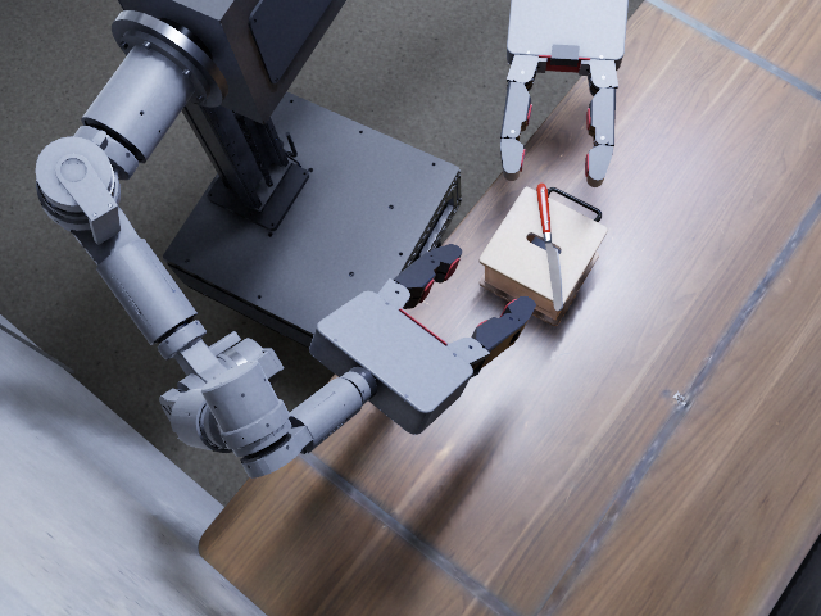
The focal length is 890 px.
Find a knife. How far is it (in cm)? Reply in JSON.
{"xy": [552, 258], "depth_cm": 137.2}
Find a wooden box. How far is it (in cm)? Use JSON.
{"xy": [574, 240], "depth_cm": 138.4}
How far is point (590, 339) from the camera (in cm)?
144.3
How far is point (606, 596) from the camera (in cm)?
131.0
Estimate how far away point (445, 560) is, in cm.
134.4
